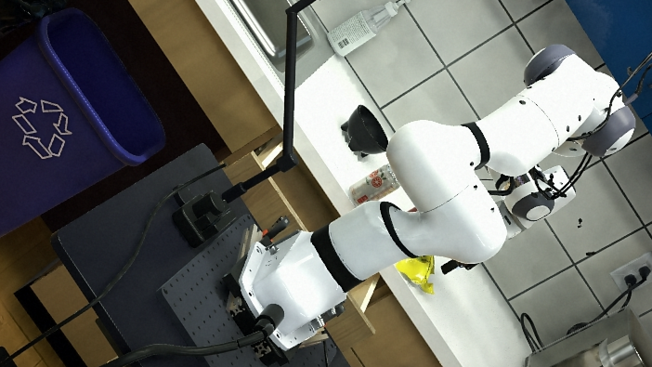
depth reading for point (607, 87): 2.10 m
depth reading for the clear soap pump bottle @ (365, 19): 3.02 m
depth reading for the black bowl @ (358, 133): 2.72 m
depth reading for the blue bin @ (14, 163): 2.69 m
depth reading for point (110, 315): 1.67 m
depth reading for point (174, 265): 1.91 m
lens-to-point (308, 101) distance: 2.67 m
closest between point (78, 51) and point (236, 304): Point (236, 304)
